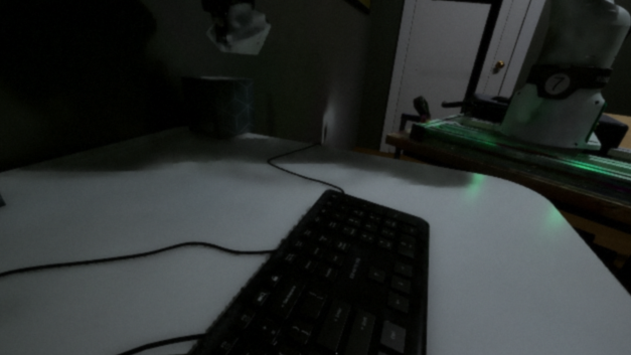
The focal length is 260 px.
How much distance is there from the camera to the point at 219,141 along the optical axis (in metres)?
0.594

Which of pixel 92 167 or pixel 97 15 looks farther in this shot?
pixel 97 15

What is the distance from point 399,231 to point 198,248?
21.7 cm

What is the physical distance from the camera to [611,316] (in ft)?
0.738

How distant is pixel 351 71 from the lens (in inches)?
83.64

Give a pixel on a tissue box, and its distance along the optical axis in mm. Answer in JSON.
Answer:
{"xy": [204, 101], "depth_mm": 582}

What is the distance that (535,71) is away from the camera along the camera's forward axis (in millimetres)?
508

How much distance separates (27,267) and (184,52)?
1.920 ft

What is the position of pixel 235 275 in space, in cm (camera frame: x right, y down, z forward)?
(-7.5, 9.2, 24.4)

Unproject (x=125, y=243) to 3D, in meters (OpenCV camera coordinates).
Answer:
(-0.200, 0.070, 0.274)

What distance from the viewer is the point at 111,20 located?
1.639 ft

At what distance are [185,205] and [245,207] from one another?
7.8 cm

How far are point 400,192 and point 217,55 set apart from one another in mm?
670

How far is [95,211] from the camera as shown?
0.323 meters

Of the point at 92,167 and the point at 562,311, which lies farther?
the point at 92,167

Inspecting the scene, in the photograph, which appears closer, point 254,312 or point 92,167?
point 254,312

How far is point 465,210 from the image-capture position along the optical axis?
14.69 inches

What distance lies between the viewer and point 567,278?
263 millimetres
